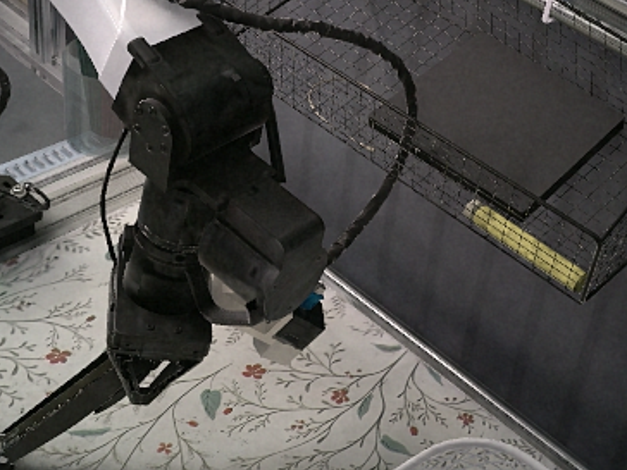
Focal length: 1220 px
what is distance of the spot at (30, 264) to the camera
Roughly 112.1 cm

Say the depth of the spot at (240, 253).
Roughly 73.9 cm

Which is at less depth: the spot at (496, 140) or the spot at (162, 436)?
The spot at (496, 140)

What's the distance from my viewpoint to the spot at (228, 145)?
Roughly 76.8 cm

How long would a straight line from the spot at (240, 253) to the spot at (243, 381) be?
Roughly 31.7 cm

